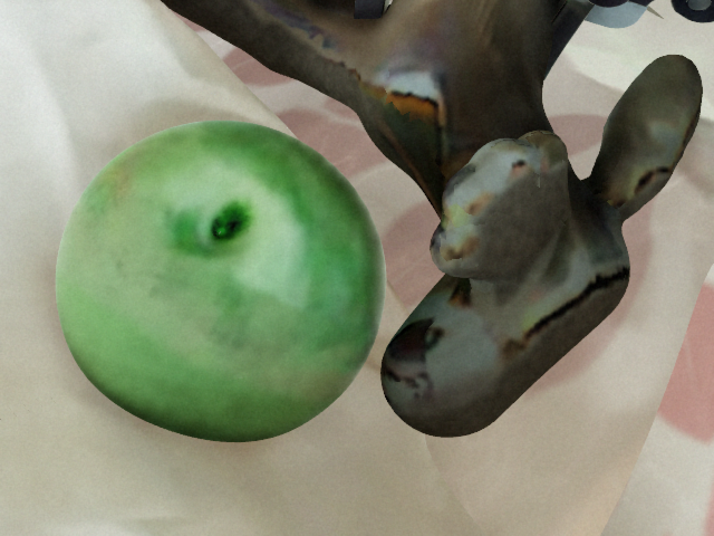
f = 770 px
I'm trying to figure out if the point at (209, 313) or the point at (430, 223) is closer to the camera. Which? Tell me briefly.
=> Going with the point at (209, 313).
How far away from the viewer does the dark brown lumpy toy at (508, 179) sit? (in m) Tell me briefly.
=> Looks like 0.16 m.
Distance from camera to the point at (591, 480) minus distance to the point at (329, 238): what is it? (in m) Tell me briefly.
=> The point at (591, 480) is farther by 0.06 m.
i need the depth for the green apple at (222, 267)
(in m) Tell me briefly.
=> Roughly 0.16 m.
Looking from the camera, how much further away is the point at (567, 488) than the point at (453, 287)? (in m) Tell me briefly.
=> 0.04 m farther.
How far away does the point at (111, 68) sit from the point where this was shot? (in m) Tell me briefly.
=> The point at (111, 68) sits about 0.19 m away.
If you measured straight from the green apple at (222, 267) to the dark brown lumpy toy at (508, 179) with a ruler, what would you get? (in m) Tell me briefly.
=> They're about 0.06 m apart.
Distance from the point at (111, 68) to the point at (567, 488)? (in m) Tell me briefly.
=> Approximately 0.17 m.
